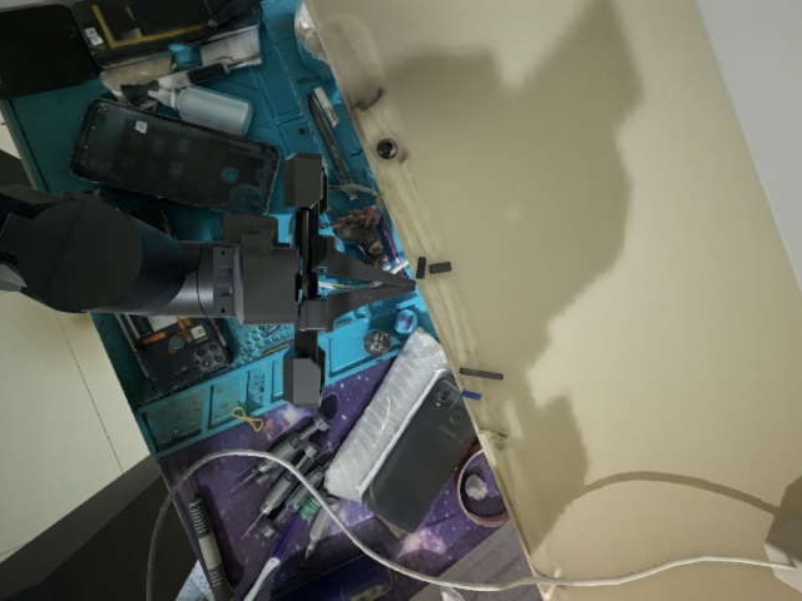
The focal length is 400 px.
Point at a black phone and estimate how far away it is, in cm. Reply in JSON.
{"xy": [6, 53], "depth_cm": 35.9}
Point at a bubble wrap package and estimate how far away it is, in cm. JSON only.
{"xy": [380, 426], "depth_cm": 41.5}
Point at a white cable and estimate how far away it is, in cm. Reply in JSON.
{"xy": [404, 570], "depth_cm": 27.8}
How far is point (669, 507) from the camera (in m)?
0.275
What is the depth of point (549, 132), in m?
0.269
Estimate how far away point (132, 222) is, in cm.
21.0
